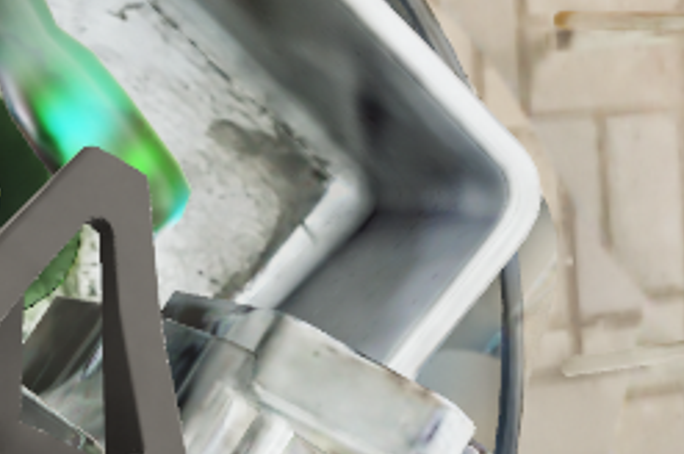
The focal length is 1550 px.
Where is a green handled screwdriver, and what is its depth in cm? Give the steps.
Position in the image: (37, 95)
Edges: (11, 117), (96, 53)
Size in the image = √((96 − 11)² + (117 − 53)²) = 106 px
Actual size ≈ 2.3 cm
Depth = focal length × actual size ÷ size in the image = 1550 × 2.3 ÷ 106 = 33.6 cm
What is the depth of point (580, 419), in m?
1.678
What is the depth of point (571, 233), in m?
1.672
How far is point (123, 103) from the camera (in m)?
0.330
